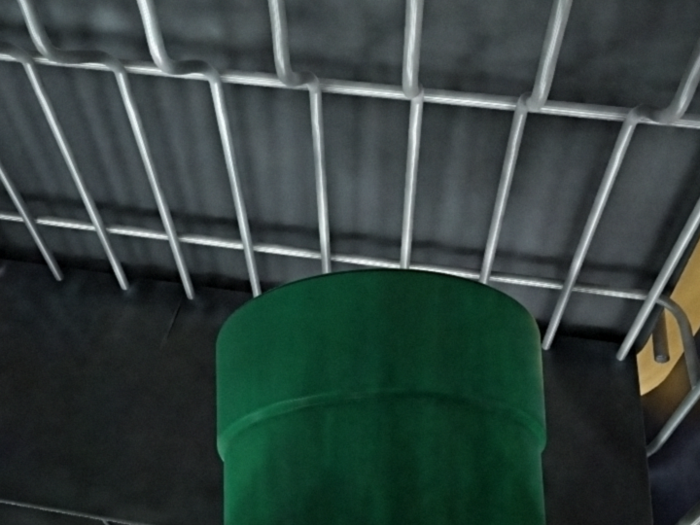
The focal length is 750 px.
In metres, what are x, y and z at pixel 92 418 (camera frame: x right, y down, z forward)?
(-0.098, 0.060, 0.286)

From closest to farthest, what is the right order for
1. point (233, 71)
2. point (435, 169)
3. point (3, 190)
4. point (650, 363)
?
1. point (233, 71)
2. point (435, 169)
3. point (3, 190)
4. point (650, 363)

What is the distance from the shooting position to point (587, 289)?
280 millimetres

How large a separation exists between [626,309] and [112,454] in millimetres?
209

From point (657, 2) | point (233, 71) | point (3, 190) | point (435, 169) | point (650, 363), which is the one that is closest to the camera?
point (657, 2)

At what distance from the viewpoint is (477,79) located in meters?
0.235

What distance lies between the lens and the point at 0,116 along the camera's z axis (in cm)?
28.3

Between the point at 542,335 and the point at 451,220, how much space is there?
69 mm

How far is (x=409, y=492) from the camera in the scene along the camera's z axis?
0.416 ft

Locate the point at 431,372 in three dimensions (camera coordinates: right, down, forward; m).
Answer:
(0.015, 0.020, 0.136)

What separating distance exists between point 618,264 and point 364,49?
13.1 cm

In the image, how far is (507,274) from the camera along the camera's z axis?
11.15 inches

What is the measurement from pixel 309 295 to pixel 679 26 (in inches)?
5.47

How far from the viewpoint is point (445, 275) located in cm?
14.7

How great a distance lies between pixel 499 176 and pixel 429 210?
31 mm

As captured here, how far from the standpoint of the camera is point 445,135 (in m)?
0.254

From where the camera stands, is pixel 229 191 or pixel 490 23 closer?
pixel 490 23

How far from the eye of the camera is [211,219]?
1.008 feet

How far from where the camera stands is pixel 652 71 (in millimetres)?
222

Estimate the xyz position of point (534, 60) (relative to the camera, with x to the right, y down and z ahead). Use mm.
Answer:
(55, -61, 226)

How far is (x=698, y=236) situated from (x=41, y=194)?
25.6 centimetres

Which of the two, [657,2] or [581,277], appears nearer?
[657,2]

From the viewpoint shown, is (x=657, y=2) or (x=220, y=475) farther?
(x=220, y=475)
